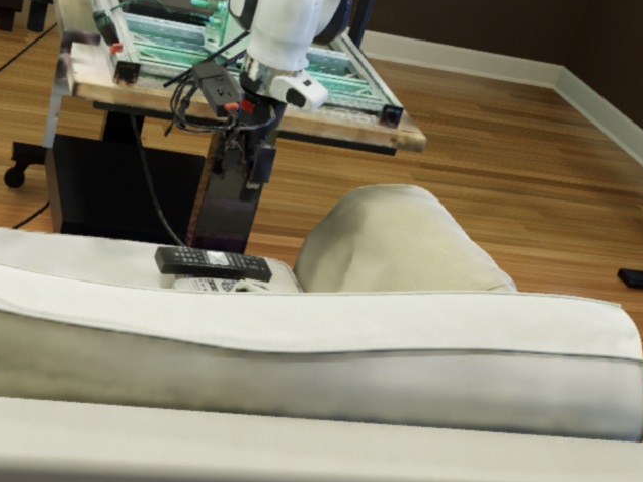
Quick one: depth of the black handset @ (x=242, y=267)?
Options: 5.5 metres | 1.9 metres | 3.3 metres
=> 1.9 metres
For the surface at (x=344, y=79) and the surface at (x=43, y=392), whose distance to the camera is larger?
Options: the surface at (x=43, y=392) | the surface at (x=344, y=79)
=> the surface at (x=344, y=79)
Can you tell how far the surface at (x=260, y=268) is from the camera?
Options: 2.0 metres | 1.1 metres | 0.6 metres
=> 2.0 metres
Which is more close to camera, the surface at (x=93, y=161) or the surface at (x=287, y=374)?
Options: the surface at (x=287, y=374) | the surface at (x=93, y=161)
=> the surface at (x=287, y=374)
Need depth of the surface at (x=613, y=459) from the camera.
Options: 2.5 metres | 5.1 metres | 1.3 metres
=> 1.3 metres
How far into the scene is the surface at (x=159, y=92), counting from the camera?
Options: 2.0 metres | 4.0 metres | 2.8 metres
=> 2.0 metres
Compute the norm of the vector from the surface at (x=93, y=161) to the black handset @ (x=242, y=267).
Options: 1.1 metres | 0.7 metres
=> 1.1 metres
